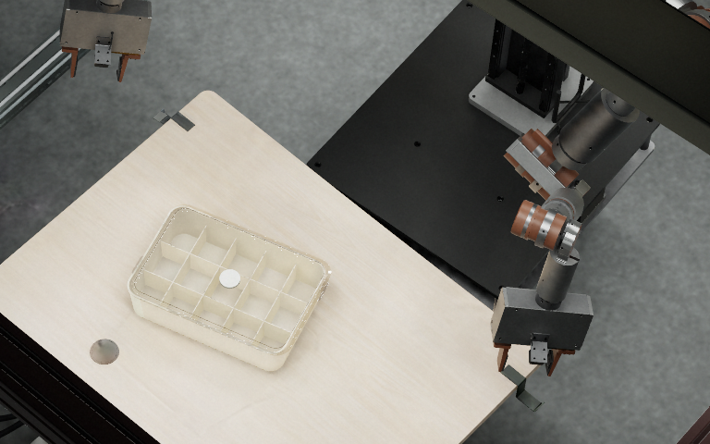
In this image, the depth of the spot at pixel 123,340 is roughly 4.51 meters.
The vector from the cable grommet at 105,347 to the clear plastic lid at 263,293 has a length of 0.28 meters.
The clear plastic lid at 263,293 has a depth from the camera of 4.48 meters.
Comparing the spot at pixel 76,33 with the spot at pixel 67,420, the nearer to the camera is the spot at pixel 67,420.
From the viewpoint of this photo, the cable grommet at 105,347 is 4.50 meters away.
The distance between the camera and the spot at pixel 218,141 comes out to 4.73 meters.
